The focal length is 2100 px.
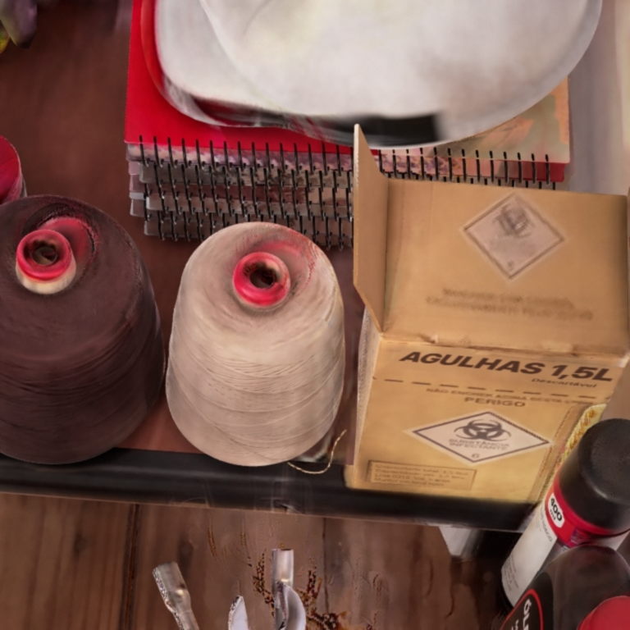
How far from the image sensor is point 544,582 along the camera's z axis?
1225mm

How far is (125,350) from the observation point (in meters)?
1.251

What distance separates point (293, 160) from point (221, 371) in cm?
15.1

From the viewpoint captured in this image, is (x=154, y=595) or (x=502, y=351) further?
(x=154, y=595)

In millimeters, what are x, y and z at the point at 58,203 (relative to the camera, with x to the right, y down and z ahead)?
(-154, -67, 1259)

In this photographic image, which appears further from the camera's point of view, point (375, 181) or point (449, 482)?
point (449, 482)

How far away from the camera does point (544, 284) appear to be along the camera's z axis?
116.6 cm

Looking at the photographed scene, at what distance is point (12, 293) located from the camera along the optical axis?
1227 millimetres

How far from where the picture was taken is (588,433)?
119.2 cm

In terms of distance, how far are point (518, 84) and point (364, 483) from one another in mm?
279

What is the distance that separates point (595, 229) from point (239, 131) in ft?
0.794

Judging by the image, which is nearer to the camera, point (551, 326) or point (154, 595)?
point (551, 326)

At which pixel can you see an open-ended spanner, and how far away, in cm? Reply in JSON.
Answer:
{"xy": [298, 623], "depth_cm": 122.5}

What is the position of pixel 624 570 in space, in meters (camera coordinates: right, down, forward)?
(0.178, 0.146, 1.202)

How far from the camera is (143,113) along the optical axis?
1.296 meters

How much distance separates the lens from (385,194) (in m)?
1.181

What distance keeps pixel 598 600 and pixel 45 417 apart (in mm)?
351

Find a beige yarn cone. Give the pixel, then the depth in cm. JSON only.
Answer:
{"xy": [243, 391], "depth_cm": 124.8}

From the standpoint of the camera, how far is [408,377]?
1193 millimetres
